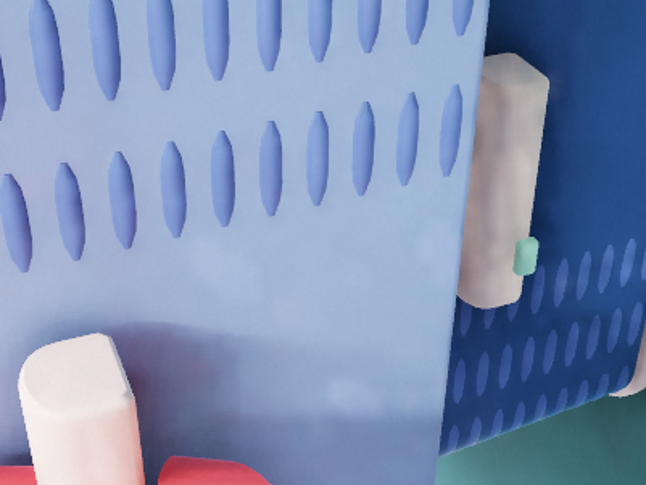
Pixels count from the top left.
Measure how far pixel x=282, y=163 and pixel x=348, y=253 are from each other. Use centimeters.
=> 1.3 cm
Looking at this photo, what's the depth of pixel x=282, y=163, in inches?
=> 3.7 in
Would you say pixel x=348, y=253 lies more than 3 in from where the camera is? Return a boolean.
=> True
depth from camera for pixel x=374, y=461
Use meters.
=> 0.123 m
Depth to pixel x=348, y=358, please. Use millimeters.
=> 112 mm
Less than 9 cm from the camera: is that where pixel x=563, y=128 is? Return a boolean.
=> False
